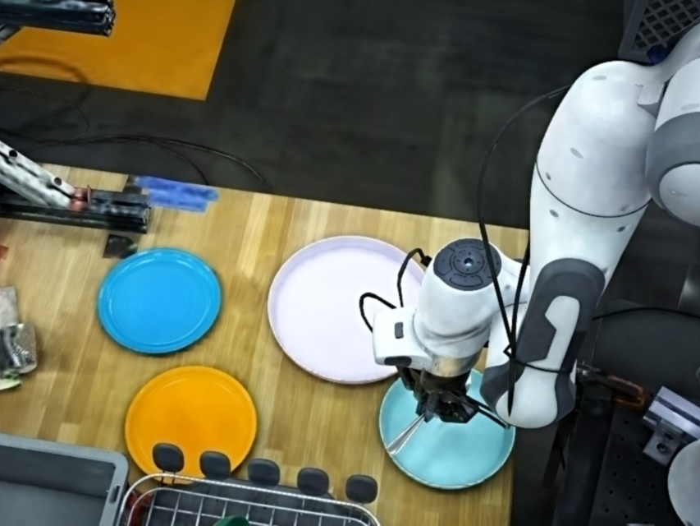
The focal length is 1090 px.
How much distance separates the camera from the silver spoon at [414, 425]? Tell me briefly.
Approximately 4.7 feet.
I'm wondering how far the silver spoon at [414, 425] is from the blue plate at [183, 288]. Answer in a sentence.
It comes to 1.4 feet.
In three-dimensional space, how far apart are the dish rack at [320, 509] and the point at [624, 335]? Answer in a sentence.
My estimate is 1.6 feet.
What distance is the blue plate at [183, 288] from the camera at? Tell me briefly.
5.3 feet or so.
